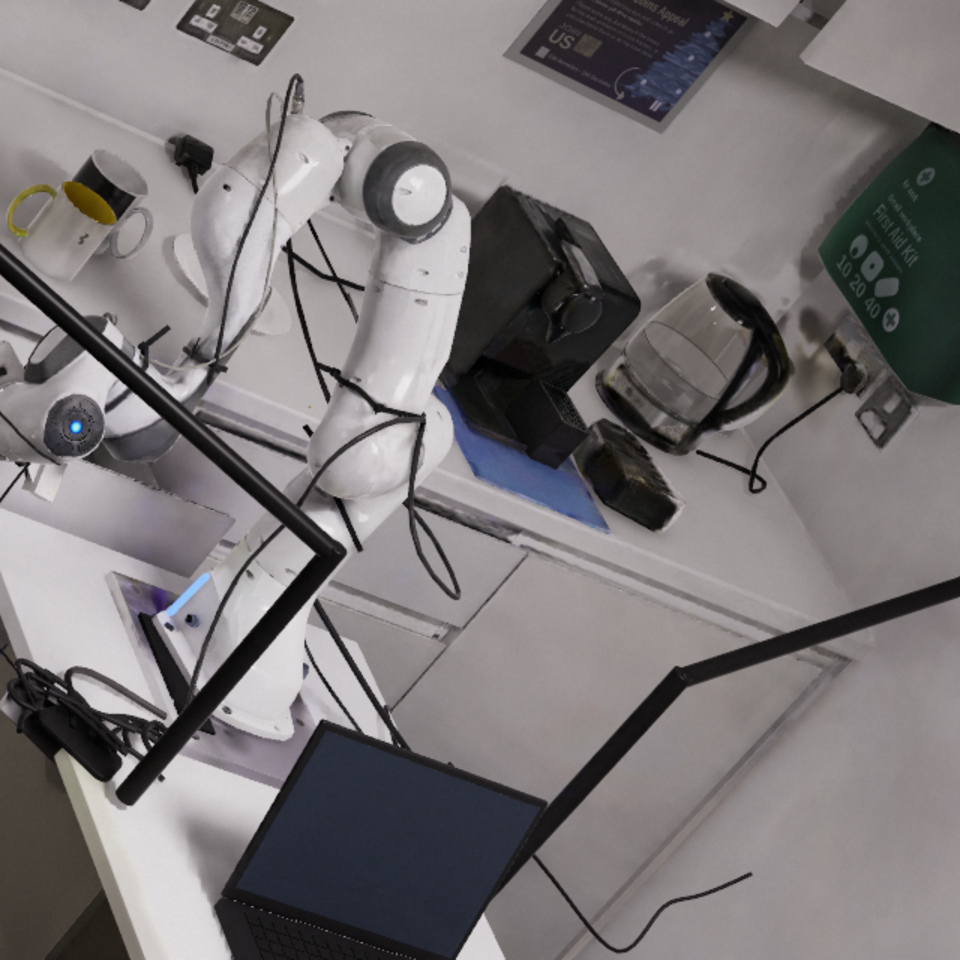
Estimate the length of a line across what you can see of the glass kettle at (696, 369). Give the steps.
Physical size ≈ 20.3 cm
Endpoints: (652, 317), (743, 425)
Size in the image = sqrt((743 - 652)^2 + (425 - 317)^2) = 141 px
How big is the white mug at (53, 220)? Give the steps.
Physical size ≈ 11.6 cm
Endpoints: (18, 193), (93, 251)
Size in the image = sqrt((93 - 18)^2 + (251 - 193)^2) = 95 px
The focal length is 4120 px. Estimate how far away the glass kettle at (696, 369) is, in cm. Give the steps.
Depth = focal length * physical size / size in the image = 4120 * 20.3 / 141 = 593.2 cm
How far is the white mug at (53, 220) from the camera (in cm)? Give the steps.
Depth = focal length * physical size / size in the image = 4120 * 11.6 / 95 = 503.1 cm
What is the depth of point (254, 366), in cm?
522.1
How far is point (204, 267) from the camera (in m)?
4.547
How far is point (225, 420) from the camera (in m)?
5.202
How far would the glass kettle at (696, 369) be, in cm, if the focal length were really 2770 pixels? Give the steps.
Depth = focal length * physical size / size in the image = 2770 * 20.3 / 141 = 398.8 cm
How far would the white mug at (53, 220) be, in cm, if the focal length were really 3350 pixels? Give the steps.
Depth = focal length * physical size / size in the image = 3350 * 11.6 / 95 = 409.1 cm
